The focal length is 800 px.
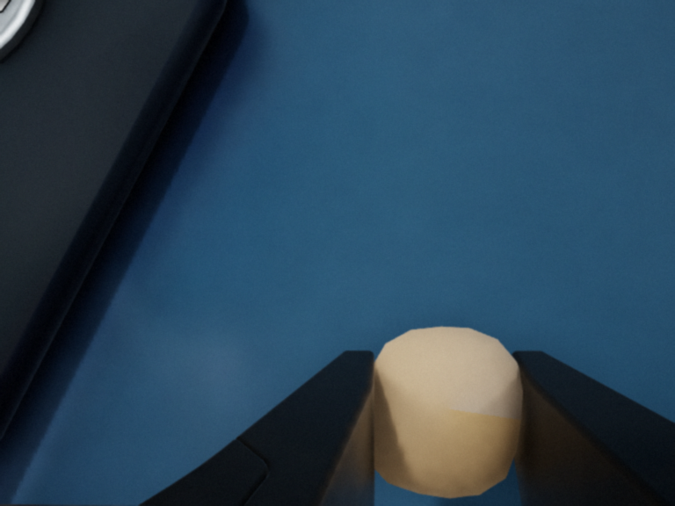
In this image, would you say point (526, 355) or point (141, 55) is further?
point (141, 55)

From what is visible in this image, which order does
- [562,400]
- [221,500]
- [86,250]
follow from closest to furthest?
1. [221,500]
2. [562,400]
3. [86,250]

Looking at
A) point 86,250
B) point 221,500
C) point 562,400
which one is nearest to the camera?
point 221,500

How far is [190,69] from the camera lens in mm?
156

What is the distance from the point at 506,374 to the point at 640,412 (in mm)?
18

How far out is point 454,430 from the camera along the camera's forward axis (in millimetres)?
93

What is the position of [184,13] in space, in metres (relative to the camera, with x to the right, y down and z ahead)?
(-0.029, -0.045, 0.151)

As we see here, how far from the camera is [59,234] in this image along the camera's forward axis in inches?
5.69

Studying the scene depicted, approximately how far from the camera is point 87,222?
0.477ft

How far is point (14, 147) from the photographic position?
0.485 ft

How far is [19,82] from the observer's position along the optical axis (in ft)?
0.492

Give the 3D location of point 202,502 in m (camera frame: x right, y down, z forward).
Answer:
(-0.011, 0.020, 0.063)

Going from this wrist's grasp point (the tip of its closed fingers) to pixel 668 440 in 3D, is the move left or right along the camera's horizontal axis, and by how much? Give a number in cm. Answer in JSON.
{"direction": "right", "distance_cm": 1.8}

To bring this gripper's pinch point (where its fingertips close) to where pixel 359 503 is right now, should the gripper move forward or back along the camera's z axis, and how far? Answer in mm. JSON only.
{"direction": "back", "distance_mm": 24}

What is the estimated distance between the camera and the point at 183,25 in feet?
0.494

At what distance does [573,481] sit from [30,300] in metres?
0.101

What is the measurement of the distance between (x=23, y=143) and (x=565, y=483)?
0.113m

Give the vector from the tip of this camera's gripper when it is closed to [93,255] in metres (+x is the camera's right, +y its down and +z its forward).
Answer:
(-0.058, -0.018, 0.039)

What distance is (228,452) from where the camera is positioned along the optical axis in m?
0.073

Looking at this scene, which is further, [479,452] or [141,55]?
[141,55]

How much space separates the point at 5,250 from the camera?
144mm

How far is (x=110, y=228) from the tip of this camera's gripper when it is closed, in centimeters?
7.3

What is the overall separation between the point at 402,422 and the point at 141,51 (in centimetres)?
9.1

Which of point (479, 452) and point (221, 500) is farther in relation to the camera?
point (479, 452)

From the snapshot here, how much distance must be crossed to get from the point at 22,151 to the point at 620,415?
114 millimetres

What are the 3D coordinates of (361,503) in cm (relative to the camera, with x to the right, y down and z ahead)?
(0.3, 2.7, 8.8)

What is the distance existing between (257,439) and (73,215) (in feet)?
0.273
